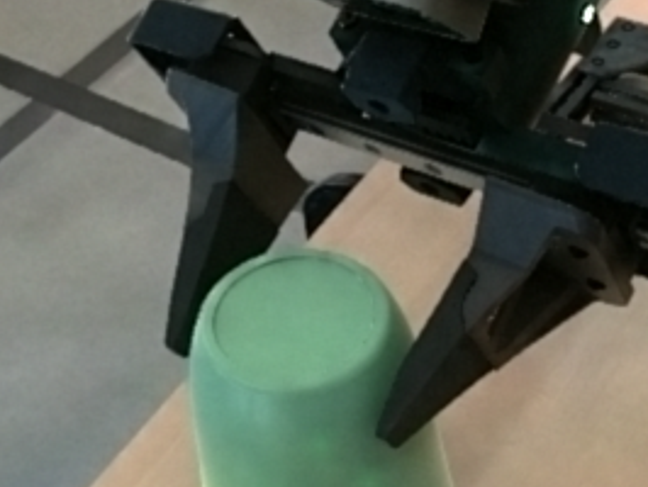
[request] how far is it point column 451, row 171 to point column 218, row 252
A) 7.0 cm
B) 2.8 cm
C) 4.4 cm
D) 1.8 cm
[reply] A
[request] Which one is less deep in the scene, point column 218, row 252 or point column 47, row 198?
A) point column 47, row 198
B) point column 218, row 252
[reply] B
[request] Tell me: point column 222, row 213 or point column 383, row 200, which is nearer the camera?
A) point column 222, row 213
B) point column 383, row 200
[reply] A
